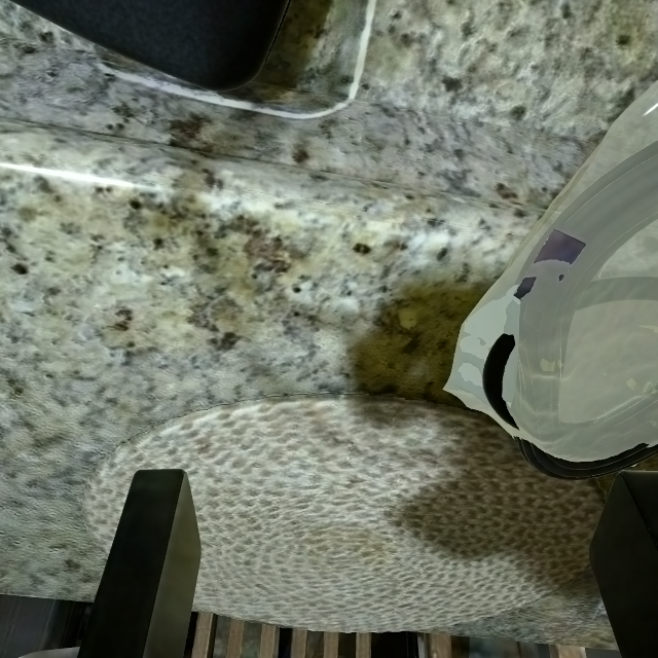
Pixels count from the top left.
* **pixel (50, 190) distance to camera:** 261 mm
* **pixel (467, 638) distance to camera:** 1261 mm
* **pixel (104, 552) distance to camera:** 508 mm
